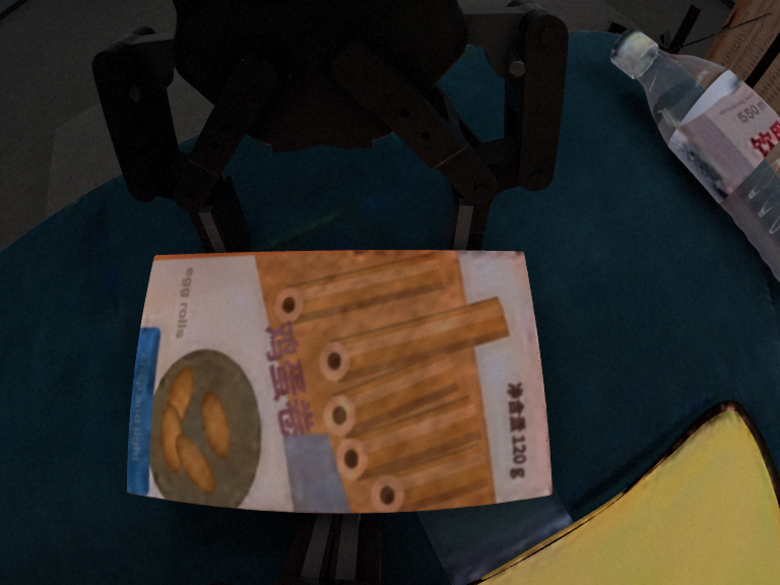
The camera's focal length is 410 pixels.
The clear water bottle near (731, 118) sits on which side of the fingers, left or right? Right
How far away does the clear water bottle near (731, 118) sit from the point where this was shot? 0.151 m
